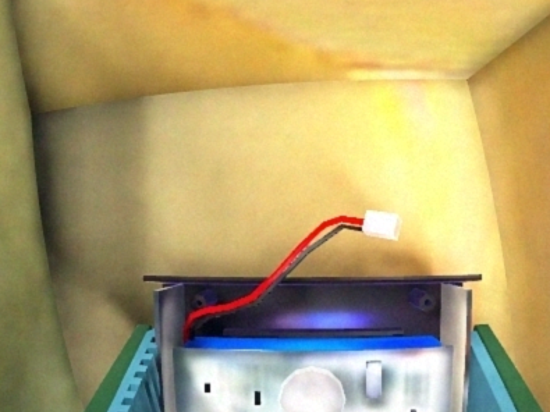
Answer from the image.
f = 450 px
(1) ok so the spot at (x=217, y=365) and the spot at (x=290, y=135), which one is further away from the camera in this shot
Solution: The spot at (x=290, y=135).
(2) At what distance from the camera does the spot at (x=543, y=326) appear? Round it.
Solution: 4 inches.
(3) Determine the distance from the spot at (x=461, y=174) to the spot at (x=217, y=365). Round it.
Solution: 4 inches.
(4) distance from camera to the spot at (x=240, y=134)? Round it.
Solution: 5 inches.
